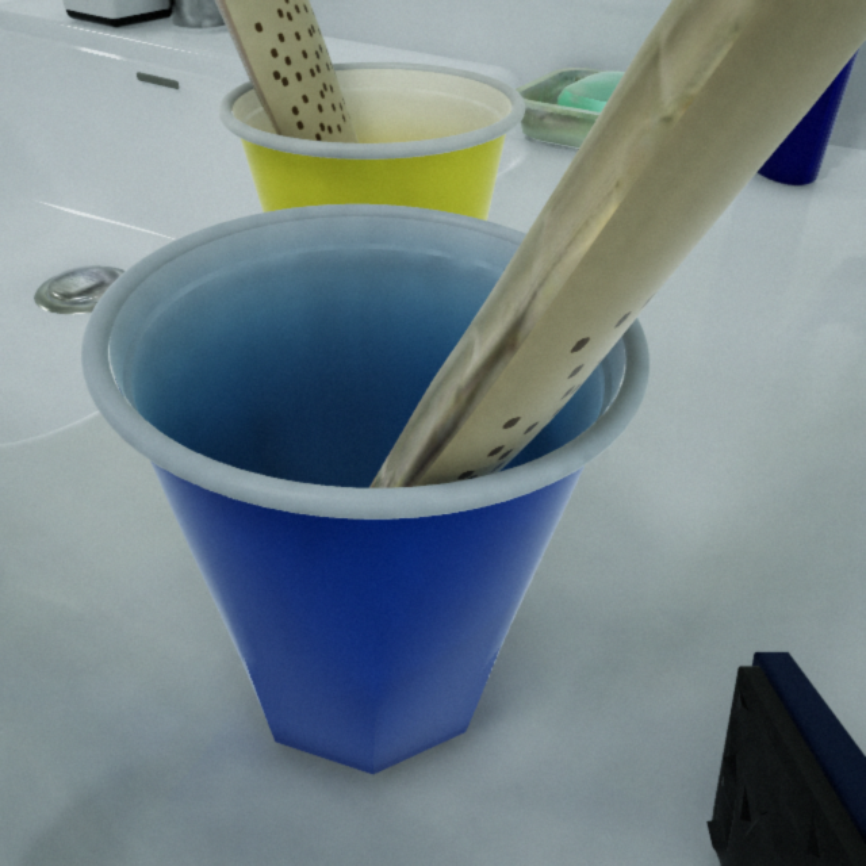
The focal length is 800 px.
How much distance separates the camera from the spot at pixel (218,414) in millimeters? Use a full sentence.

The depth of the spot at pixel (218,414) is 137 millimeters.

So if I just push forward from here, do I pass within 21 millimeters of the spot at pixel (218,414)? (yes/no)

no

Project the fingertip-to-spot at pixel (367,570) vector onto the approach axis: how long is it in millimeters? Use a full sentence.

Counting only the direction the gripper points, the spot at pixel (367,570) is ahead of the jaw tips by 11 millimeters.

